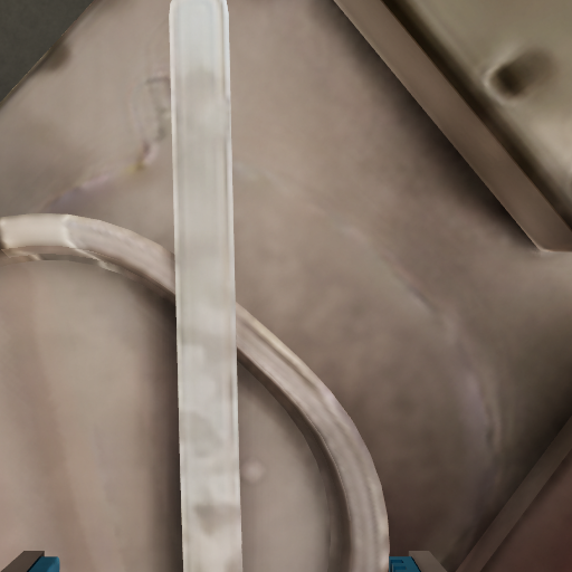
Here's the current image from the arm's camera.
real distance point (296, 453) to the grey strip at (209, 190) = 0.063 m
the grey strip at (209, 190) depth = 0.207 m
depth reading for point (207, 12) = 0.207 m
point (8, 335) camera distance = 0.220 m
point (21, 537) depth estimate = 0.220 m
point (296, 453) depth = 0.221 m
viewer distance to point (3, 513) = 0.220 m
point (120, 454) depth = 0.221 m
